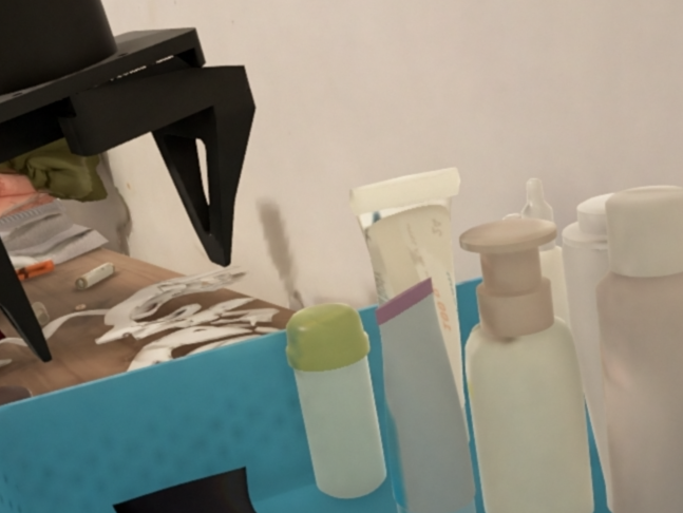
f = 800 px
Input: Which is the more faraway one, the spot at (x=582, y=245) or the container at pixel (x=322, y=331)?
A: the spot at (x=582, y=245)
B: the container at pixel (x=322, y=331)
Output: B
Input: Which is the more faraway one, the spot at (x=365, y=417) or the translucent squeeze tube at pixel (x=428, y=420)?
A: the spot at (x=365, y=417)
B: the translucent squeeze tube at pixel (x=428, y=420)
Output: A
Input: Which is the more faraway one, the pump dispenser bottle at pixel (x=544, y=449) or the spot at (x=64, y=143)?
A: the spot at (x=64, y=143)
B: the pump dispenser bottle at pixel (x=544, y=449)
Output: A
Input: Which is the more faraway one, the spot at (x=261, y=364) or the spot at (x=226, y=164)?
A: the spot at (x=226, y=164)
B: the spot at (x=261, y=364)
Output: B
Input: Depth of the spot at (x=221, y=212) from the viewer?
A: 0.329 m
B: 0.492 m
C: 1.095 m
D: 0.734 m
Output: A
Input: how far is the spot at (x=582, y=245) from the container at pixel (x=322, y=331) in real life
A: 0.027 m
B: 0.117 m
C: 0.243 m
D: 0.056 m
Output: B
